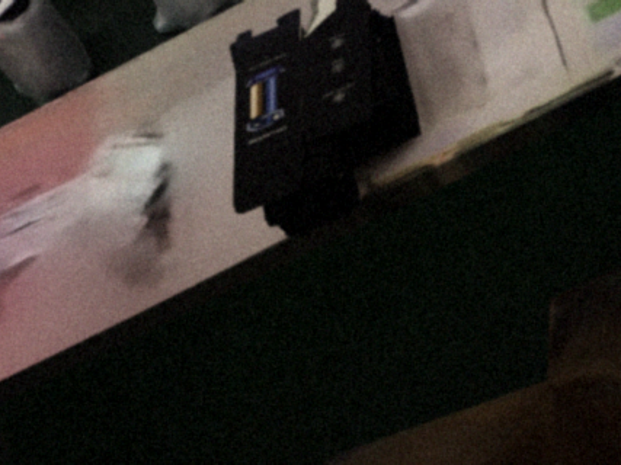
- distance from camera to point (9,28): 2.92 metres.
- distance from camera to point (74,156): 2.87 metres.
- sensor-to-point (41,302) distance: 2.72 metres.
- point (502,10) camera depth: 2.67 metres.
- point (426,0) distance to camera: 2.75 metres.
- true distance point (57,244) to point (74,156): 0.14 metres.
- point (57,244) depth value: 2.77 metres.
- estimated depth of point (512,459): 2.63 metres.
